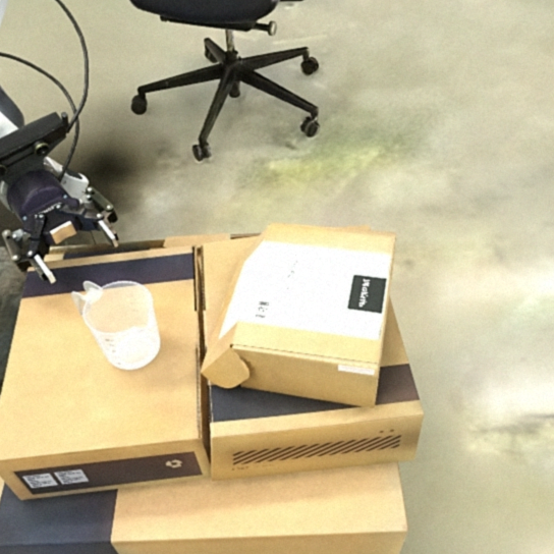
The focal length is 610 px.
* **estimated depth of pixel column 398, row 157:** 2152 millimeters
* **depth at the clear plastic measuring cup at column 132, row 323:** 775 millimeters
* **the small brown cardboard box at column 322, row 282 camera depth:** 709 millimeters
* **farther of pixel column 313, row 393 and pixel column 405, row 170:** Pixel column 405, row 170
